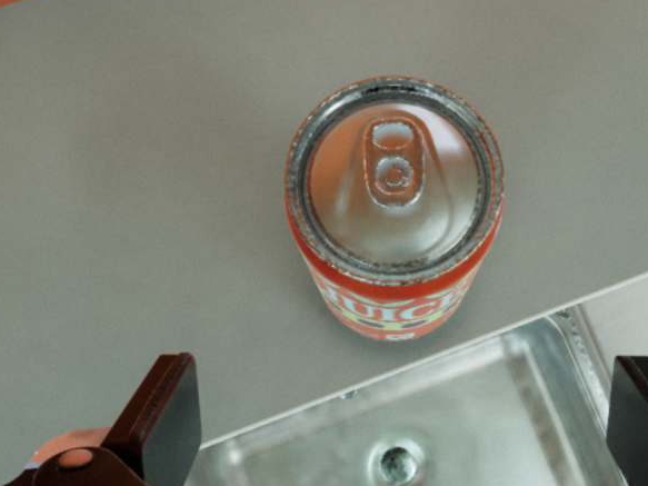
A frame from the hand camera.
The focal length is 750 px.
camera-to-red can at 420,231 distance: 18 centimetres
Euclidean distance the red can at 420,231 to the spot at 290,225: 3 centimetres
closest between the spot at 290,225 and the spot at 508,124: the spot at 290,225
true distance the spot at 597,280 to the spot at 56,96: 22 centimetres
lens-to-spot at 76,290 distance: 29 centimetres
camera depth of the spot at 56,96: 31 centimetres
the spot at 357,216 distance from viewpoint: 18 centimetres
the spot at 402,56 observed depth: 30 centimetres
